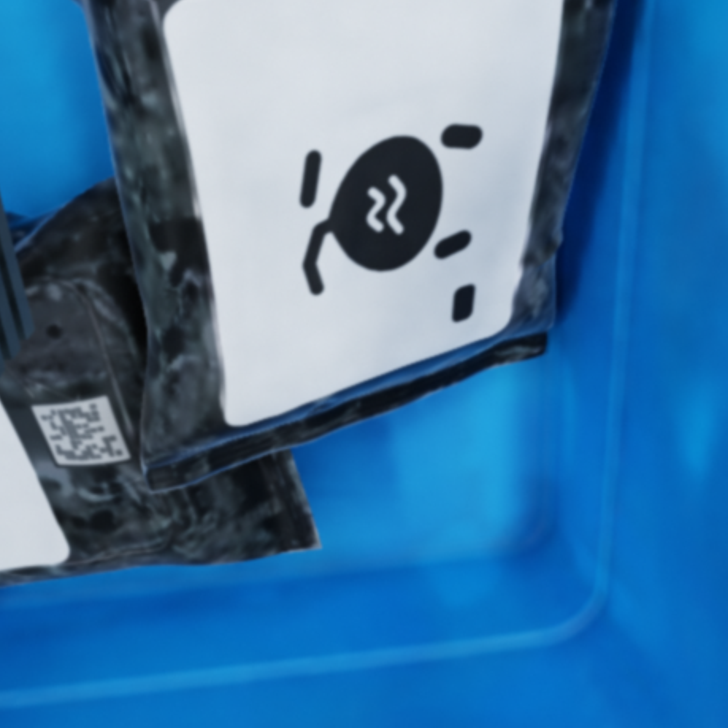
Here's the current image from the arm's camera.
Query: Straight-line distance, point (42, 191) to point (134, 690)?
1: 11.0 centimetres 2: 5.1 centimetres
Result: 1
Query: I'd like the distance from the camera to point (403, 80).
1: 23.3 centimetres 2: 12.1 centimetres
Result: 2
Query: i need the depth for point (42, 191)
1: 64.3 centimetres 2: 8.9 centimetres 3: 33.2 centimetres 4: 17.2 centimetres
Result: 4
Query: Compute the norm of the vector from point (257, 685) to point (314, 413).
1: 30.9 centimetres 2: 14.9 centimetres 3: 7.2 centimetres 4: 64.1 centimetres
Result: 3
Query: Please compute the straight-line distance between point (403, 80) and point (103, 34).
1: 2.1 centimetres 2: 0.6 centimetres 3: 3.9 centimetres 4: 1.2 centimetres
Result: 3
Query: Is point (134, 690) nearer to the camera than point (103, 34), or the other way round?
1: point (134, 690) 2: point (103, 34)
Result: 2
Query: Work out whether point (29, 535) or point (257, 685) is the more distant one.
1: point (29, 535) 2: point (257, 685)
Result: 2
